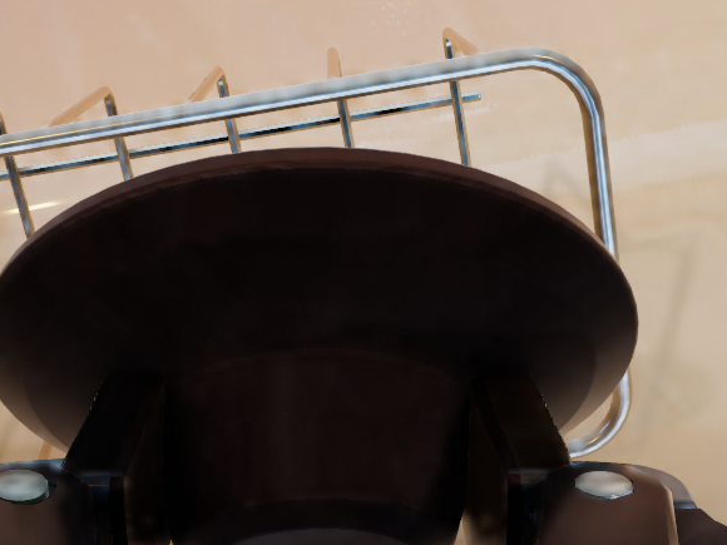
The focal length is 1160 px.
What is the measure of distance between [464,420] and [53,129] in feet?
0.26

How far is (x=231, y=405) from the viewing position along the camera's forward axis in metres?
0.13

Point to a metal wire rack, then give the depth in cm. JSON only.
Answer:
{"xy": [369, 82], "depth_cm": 17.4}

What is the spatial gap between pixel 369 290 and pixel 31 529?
0.154 feet

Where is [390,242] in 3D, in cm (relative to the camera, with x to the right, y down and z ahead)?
(0.3, -0.3, 12.3)

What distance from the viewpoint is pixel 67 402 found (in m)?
0.15

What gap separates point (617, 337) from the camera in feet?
0.48

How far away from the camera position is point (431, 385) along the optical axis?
13.4 cm

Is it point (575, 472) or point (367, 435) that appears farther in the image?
point (367, 435)

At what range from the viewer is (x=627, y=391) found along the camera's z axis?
0.633ft

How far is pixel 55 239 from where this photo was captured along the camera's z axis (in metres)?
0.13

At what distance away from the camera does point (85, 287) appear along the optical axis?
12.8 cm

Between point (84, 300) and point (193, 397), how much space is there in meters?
0.02

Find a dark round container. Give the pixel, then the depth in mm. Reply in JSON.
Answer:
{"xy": [272, 357], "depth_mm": 130}

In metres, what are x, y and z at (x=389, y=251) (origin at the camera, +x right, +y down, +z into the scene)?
(0.003, -0.002, 0.124)

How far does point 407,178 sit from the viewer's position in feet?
0.39

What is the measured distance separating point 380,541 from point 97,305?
1.65 inches

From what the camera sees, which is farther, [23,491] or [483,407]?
[483,407]
